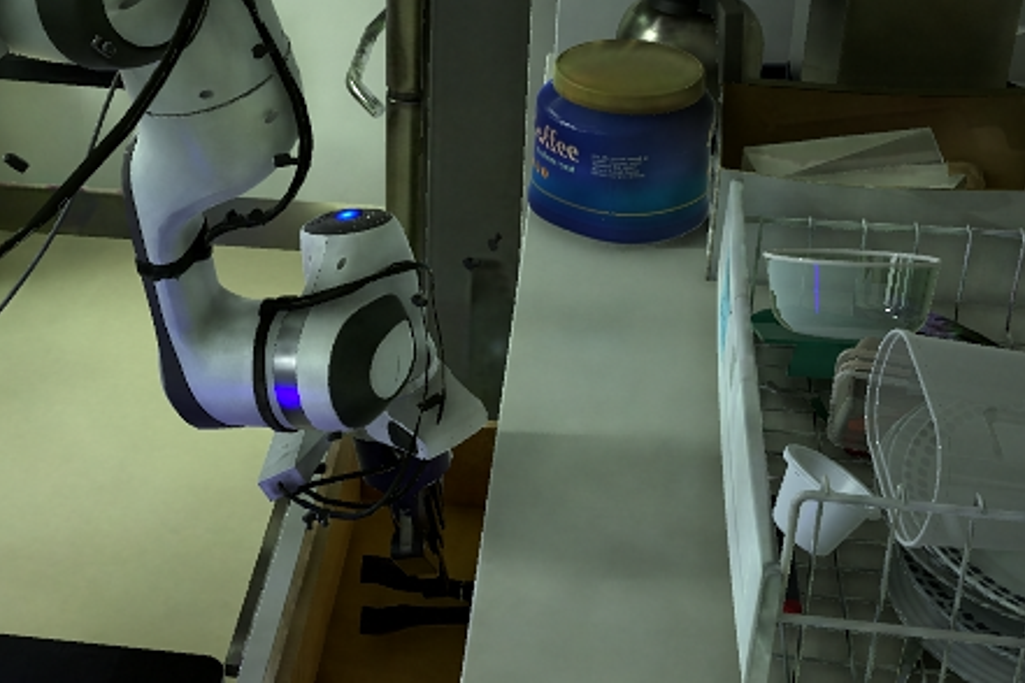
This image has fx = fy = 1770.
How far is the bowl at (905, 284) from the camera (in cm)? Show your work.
Real span ≈ 13.3 cm
Edge pixels: (769, 293), (934, 293)
Span in the image = 934 − 769 = 165 px
Depth = focal length × real span ÷ span in the image = 1770 × 13.3 ÷ 165 = 142.7 cm
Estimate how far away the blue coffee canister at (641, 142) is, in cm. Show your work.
Real span ≈ 17.2 cm
Edge pixels: (535, 134), (710, 148)
Span in the image = √((710 − 535)² + (148 − 134)²) = 176 px
Depth = focal length × real span ÷ span in the image = 1770 × 17.2 ÷ 176 = 173.0 cm
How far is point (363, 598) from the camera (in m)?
1.522
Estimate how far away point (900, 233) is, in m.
1.607
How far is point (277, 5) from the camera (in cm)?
326.2
